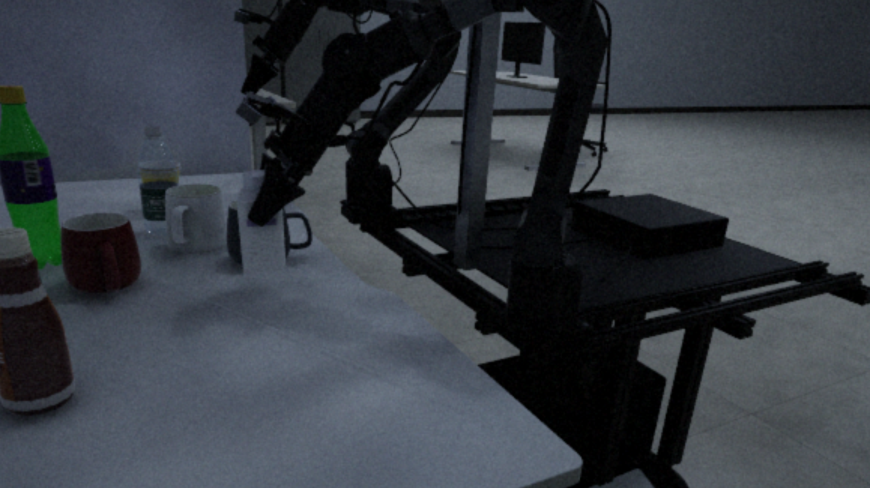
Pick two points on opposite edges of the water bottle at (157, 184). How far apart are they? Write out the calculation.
Actual size: about 17.6 cm
Edge pixels: (157, 126), (157, 235)
Size in the image = 235 - 126 = 109 px
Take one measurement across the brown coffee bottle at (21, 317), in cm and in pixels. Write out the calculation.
Actual size: about 14.3 cm
Edge pixels: (10, 258), (41, 414)
Size in the image = sqrt((41 - 10)^2 + (414 - 258)^2) = 159 px
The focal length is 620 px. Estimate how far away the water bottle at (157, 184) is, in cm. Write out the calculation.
Distance = focal length * actual size / size in the image = 620 * 17.6 / 109 = 100.1 cm
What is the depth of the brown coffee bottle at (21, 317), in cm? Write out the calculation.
Distance = focal length * actual size / size in the image = 620 * 14.3 / 159 = 55.8 cm
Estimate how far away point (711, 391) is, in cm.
212.8
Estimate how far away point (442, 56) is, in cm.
121.8
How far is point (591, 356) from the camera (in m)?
1.47
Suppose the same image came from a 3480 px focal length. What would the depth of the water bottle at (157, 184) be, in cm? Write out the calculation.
Distance = focal length * actual size / size in the image = 3480 * 17.6 / 109 = 561.9 cm
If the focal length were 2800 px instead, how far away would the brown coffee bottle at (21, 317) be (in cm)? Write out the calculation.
Distance = focal length * actual size / size in the image = 2800 * 14.3 / 159 = 251.8 cm
